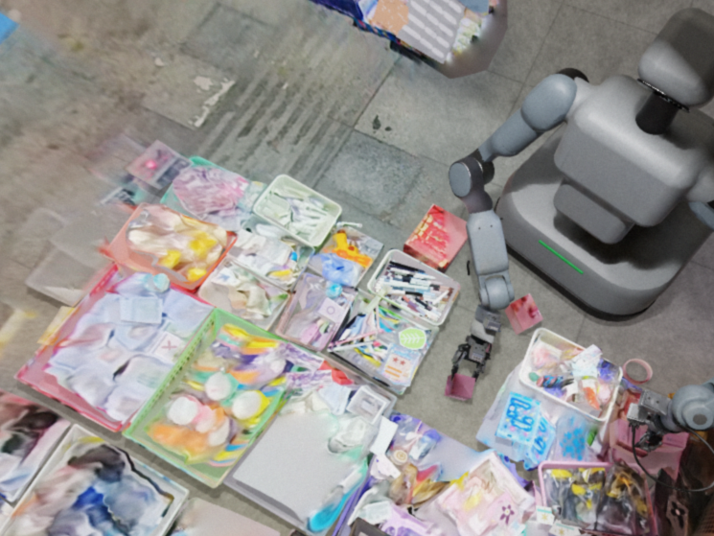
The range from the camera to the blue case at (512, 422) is 1.71m.
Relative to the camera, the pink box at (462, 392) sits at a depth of 1.85m.
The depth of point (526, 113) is 1.52m.
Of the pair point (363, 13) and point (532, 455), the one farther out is point (363, 13).
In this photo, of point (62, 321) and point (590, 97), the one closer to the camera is point (590, 97).
